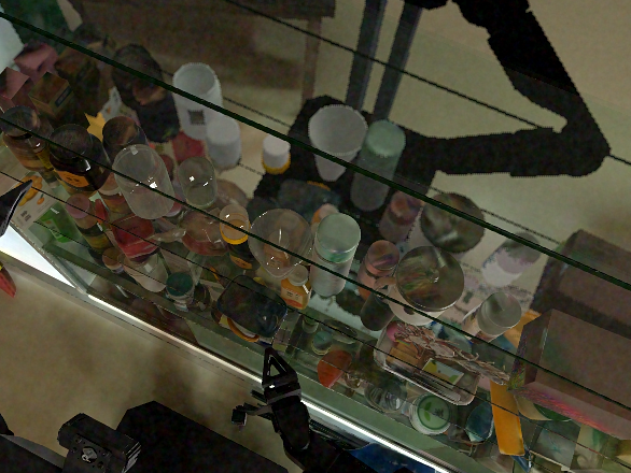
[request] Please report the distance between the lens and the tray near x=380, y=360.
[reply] About 1195 mm
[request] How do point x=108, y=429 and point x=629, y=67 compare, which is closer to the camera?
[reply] Point x=629, y=67
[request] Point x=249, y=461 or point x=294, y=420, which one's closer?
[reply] Point x=294, y=420
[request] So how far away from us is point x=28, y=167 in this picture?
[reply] About 1013 mm
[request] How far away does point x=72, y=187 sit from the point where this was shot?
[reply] About 1012 mm
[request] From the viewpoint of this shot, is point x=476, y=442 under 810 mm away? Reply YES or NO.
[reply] NO
